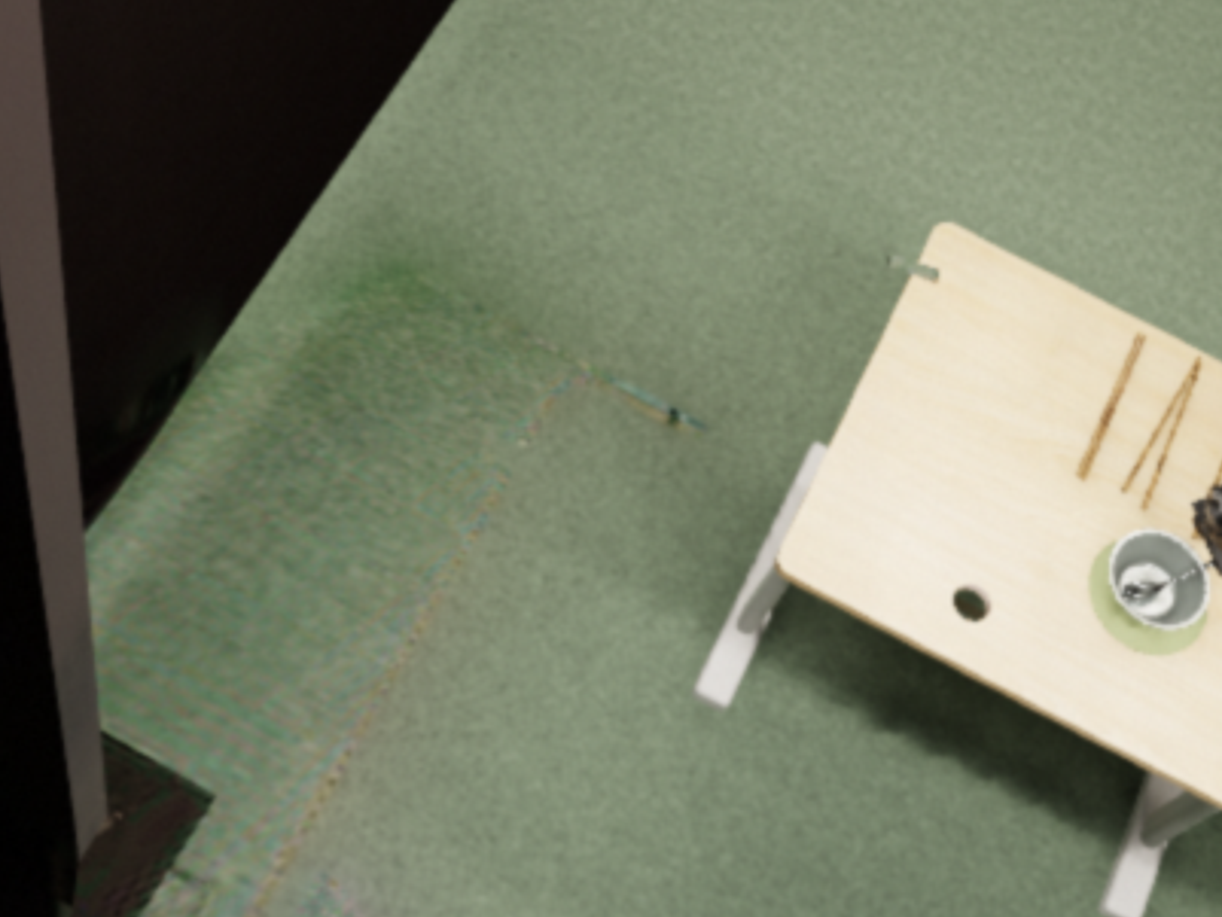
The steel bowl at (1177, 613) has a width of 0.14m.
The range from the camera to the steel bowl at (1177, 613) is 2.70m.
